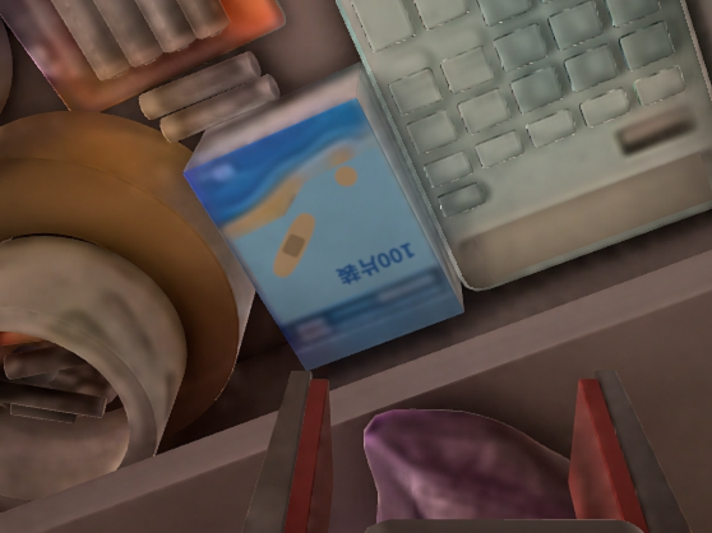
(1) how far to strafe and how far to raise or lower to aim at the loose battery at (216,73)
(in millimeters)
Solution: left by 82 mm / up by 8 mm
(2) Find the gripper displacement, left-right and up-down in the camera view, that aligns it with the mint green calculator at (592,102). (in millimeters)
Solution: right by 62 mm / up by 1 mm
(3) What is the remaining forward travel for the fingers to reach the mint green calculator at (592,102), in millimeters?
Solution: about 192 mm
(4) How far would the fingers have to move in a straight line to touch pixel (277,55), in millimeters?
Solution: about 223 mm
(5) If the end effector travels 190 mm straight along where it's pointed, does it stop short of pixel (683,425)? (yes/no)
Solution: no
